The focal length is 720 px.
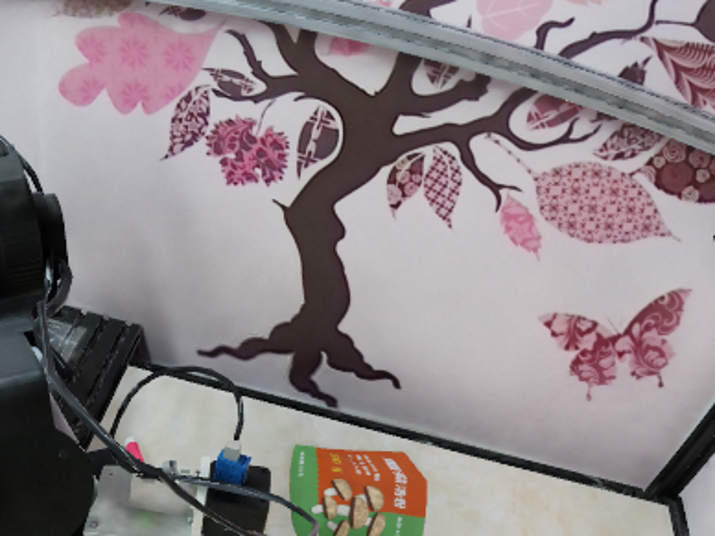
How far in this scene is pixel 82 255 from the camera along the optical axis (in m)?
0.807

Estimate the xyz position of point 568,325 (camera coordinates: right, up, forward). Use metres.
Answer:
(0.241, -0.060, 0.795)

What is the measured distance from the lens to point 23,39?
2.148ft

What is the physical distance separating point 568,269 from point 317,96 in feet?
1.046

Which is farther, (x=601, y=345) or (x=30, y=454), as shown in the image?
(x=601, y=345)

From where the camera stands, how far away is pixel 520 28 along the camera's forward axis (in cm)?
61.9

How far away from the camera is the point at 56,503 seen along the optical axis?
9.18 inches

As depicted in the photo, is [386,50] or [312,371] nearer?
[386,50]

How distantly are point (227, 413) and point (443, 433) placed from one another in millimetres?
291

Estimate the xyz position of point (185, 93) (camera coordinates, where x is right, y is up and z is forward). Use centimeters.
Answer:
(-16.6, 17.5, 68.3)

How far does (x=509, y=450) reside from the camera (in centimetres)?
90.9

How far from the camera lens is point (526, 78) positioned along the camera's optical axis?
612 millimetres

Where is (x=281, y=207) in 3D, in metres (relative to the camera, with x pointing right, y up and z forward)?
(-0.079, 0.064, 0.750)

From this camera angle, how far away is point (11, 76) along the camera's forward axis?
679 mm

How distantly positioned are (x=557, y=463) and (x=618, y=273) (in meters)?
0.300

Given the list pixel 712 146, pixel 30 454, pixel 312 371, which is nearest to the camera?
pixel 30 454

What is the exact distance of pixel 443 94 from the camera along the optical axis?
664 mm

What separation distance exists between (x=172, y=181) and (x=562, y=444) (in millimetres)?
584

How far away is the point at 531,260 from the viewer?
0.755m

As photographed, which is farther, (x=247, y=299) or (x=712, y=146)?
(x=247, y=299)

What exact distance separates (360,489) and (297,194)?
0.313 metres

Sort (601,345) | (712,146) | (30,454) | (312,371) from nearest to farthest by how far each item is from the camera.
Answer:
(30,454), (712,146), (601,345), (312,371)

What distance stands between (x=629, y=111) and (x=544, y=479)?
44.4 cm
